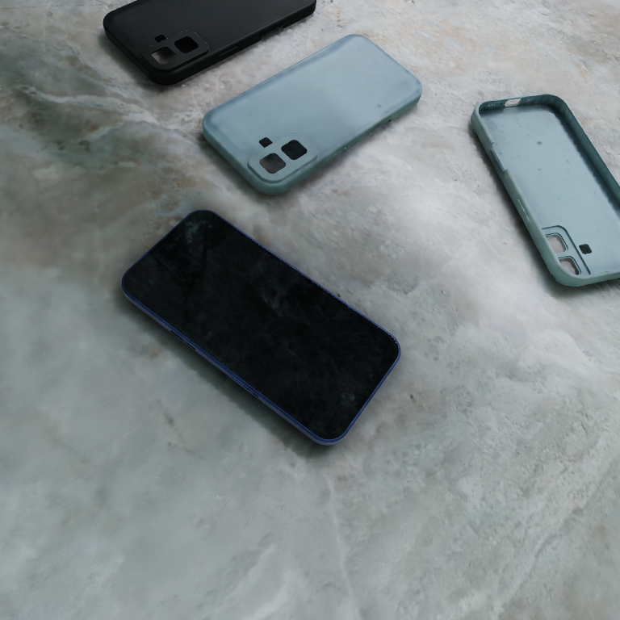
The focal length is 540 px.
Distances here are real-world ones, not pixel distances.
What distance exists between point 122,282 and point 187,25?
0.672 feet

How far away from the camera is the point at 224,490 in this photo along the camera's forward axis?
0.26m

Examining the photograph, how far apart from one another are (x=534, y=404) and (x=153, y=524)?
206 millimetres

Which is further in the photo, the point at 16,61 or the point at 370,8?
the point at 370,8

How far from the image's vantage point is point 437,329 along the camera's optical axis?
307mm

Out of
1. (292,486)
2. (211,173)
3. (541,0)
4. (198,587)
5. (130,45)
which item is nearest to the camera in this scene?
(198,587)

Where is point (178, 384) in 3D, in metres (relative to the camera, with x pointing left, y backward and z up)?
(0.068, -0.277, -0.039)

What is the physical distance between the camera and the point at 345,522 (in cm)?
25.7

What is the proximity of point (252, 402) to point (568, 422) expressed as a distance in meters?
0.17

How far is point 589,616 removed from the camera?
0.25 meters

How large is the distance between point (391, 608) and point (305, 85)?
1.033 feet

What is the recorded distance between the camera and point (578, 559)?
0.26 meters

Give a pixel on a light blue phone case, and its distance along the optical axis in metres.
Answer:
(539, 157), 0.371 metres

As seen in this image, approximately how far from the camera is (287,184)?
0.33 m

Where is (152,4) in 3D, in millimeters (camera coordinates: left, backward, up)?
(112, -380, 217)

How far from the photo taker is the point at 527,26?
43.5 cm

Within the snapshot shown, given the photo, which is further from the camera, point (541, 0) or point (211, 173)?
point (541, 0)

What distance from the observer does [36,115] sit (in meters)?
0.34
